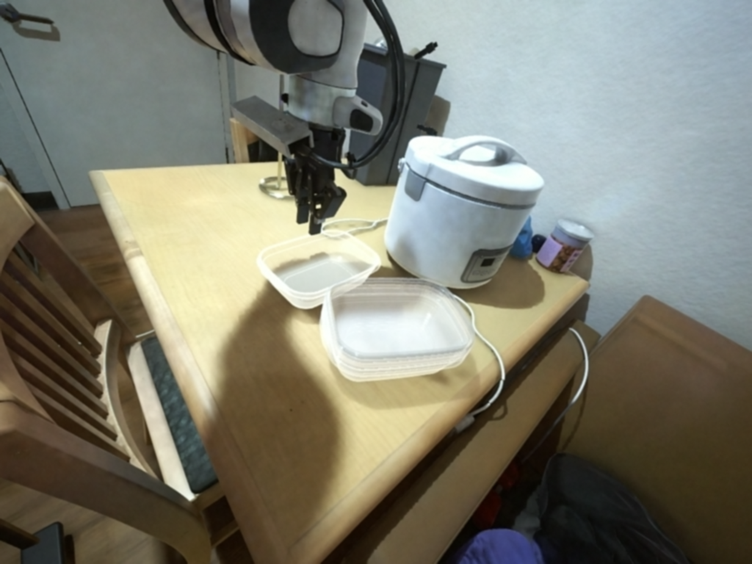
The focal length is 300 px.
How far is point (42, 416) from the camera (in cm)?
26.5
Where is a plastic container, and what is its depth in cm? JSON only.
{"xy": [386, 311], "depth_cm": 49.3}
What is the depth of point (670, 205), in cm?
66.3
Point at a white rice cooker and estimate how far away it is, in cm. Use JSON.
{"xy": [471, 222], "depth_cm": 50.7}
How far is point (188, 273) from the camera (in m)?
0.511
